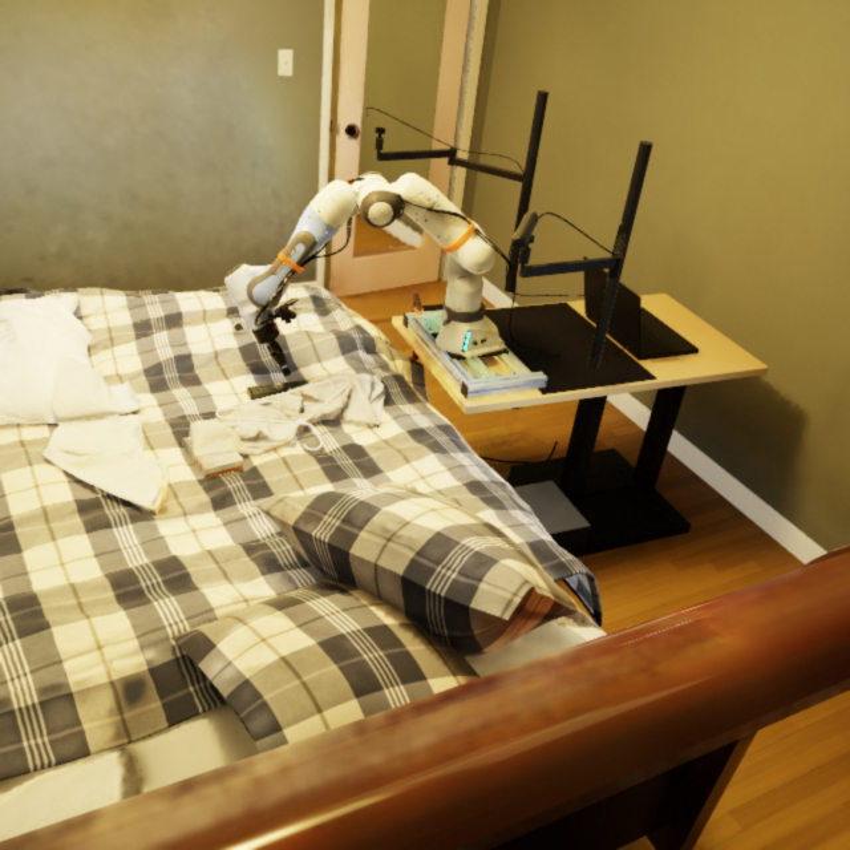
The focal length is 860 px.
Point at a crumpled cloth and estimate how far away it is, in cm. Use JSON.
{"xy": [202, 440], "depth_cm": 235.6}
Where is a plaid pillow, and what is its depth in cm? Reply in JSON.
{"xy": [465, 574], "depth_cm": 164.4}
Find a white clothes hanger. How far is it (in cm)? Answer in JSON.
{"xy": [303, 421], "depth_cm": 247.9}
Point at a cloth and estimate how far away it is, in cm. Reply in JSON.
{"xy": [104, 449], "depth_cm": 228.3}
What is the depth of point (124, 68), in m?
3.690
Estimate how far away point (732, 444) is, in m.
3.463
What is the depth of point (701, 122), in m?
3.325
